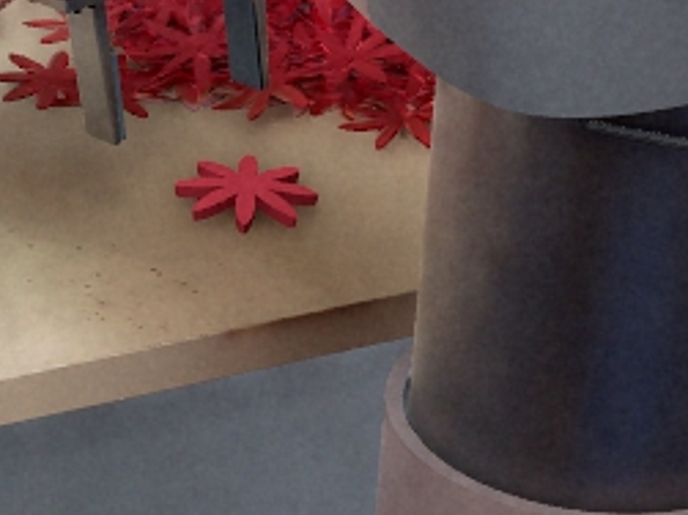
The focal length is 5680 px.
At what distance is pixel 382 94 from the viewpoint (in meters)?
2.71

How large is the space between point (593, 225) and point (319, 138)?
1.641 feet

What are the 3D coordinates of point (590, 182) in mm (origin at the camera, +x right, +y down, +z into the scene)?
(95, -29, 2189)

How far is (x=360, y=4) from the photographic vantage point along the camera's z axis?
217.8 centimetres

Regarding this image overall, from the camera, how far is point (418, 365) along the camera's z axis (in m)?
2.30

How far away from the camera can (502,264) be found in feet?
7.30

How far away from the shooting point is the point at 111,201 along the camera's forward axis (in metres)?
2.62

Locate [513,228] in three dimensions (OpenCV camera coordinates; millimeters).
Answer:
(66, -11, 2214)

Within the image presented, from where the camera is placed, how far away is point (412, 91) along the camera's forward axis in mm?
2722

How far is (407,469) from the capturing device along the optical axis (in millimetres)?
2295

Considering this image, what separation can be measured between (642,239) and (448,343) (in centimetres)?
10.8

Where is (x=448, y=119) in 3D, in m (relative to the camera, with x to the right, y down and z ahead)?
(0.041, -0.054, 2.232)

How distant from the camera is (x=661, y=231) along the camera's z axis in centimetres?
219.8

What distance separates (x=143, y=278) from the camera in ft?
8.39
